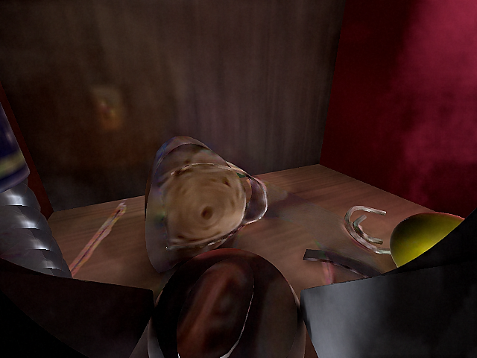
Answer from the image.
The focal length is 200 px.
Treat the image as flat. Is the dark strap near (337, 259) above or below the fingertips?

above

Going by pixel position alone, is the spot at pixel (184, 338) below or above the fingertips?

below

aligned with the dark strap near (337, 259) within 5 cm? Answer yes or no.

no

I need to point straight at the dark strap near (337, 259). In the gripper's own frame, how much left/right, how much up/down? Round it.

right: 10 cm and down: 3 cm

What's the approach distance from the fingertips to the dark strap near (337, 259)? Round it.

8 cm

